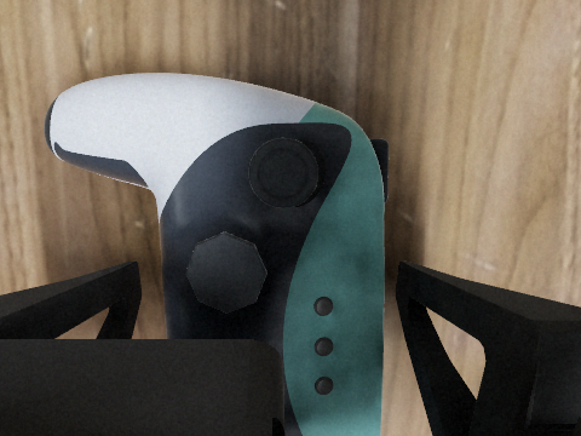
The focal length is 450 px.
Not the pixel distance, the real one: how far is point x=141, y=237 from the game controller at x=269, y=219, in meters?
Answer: roughly 0.069 meters
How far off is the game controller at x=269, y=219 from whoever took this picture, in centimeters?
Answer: roughly 12.2 centimeters
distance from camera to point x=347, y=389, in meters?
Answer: roughly 0.134 meters
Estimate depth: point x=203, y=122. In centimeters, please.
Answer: roughly 11.8 centimeters
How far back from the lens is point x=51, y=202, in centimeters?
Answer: roughly 16.5 centimeters
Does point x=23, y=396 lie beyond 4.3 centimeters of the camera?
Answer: yes
